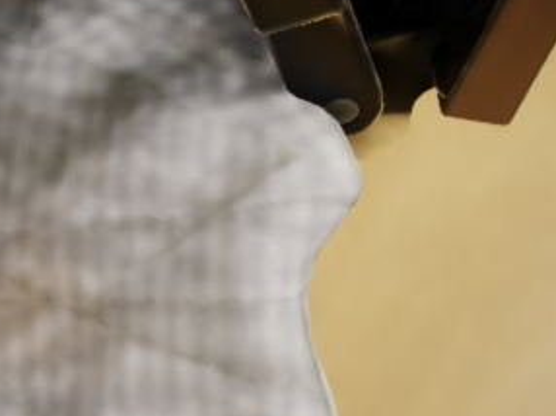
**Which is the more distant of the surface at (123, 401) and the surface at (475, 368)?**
The surface at (475, 368)

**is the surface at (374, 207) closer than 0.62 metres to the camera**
Yes

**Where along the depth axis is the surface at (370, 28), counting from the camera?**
0.288 metres

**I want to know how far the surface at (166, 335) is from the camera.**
0.284 metres

